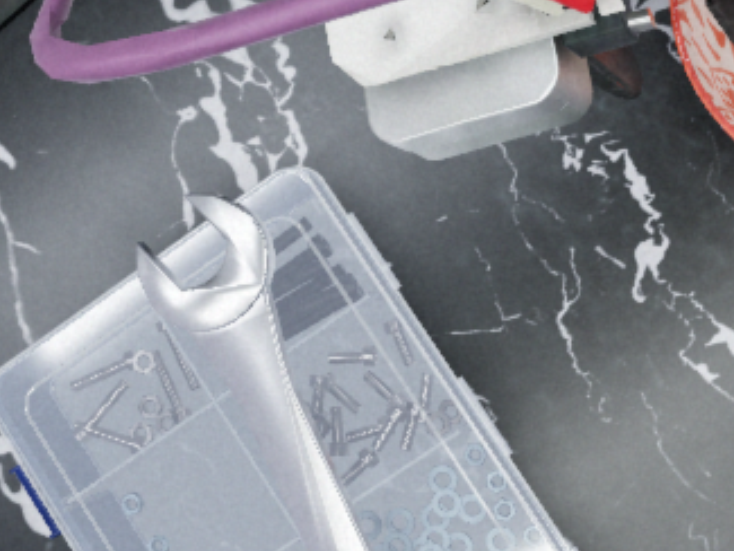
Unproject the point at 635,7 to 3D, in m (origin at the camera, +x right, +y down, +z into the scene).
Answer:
(0.087, -0.087, 0.536)

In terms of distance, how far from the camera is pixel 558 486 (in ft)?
1.78

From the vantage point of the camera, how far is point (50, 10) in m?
0.32

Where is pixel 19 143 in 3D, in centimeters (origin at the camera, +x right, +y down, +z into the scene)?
(-12.4, -4.7, 57.7)

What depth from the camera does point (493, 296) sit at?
0.55 metres

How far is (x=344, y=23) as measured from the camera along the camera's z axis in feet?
1.08

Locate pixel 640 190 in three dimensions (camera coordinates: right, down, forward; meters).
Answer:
(0.089, -0.028, 0.536)

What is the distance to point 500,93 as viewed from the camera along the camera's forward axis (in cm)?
32.0

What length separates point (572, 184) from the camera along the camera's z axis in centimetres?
54.0

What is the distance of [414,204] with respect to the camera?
1.805 ft

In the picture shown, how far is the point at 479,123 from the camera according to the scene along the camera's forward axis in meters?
0.32

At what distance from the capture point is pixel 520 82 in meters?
0.32
